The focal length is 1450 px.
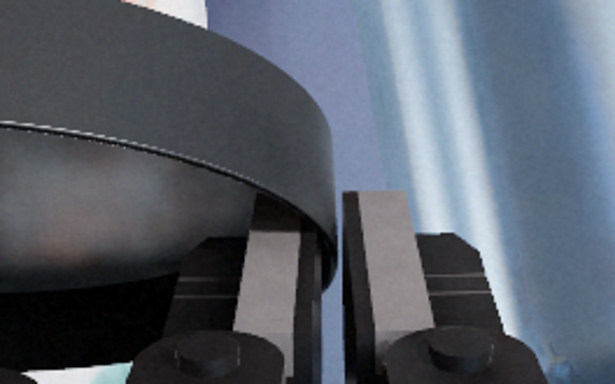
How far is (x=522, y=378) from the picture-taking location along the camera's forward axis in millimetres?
111

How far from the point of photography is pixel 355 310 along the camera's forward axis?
4.94 inches

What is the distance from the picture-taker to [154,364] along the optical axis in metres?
0.12

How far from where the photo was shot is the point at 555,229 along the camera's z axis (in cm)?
48.1

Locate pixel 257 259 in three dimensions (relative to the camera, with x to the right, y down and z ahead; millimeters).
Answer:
(-5, 6, 136)

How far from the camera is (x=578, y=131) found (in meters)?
0.48

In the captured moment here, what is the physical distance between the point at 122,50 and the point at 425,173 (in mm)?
376

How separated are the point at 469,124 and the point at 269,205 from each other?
36.3 centimetres

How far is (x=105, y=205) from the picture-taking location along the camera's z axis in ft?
0.52

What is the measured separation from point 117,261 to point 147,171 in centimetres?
3.3

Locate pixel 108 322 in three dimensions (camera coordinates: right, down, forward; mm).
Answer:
(-26, 17, 191)

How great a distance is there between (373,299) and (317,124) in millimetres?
24

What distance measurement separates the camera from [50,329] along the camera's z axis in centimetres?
19.3

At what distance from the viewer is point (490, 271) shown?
494mm

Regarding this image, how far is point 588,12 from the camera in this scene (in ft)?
1.57

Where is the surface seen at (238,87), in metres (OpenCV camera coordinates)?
(-0.006, -0.010, 0.131)
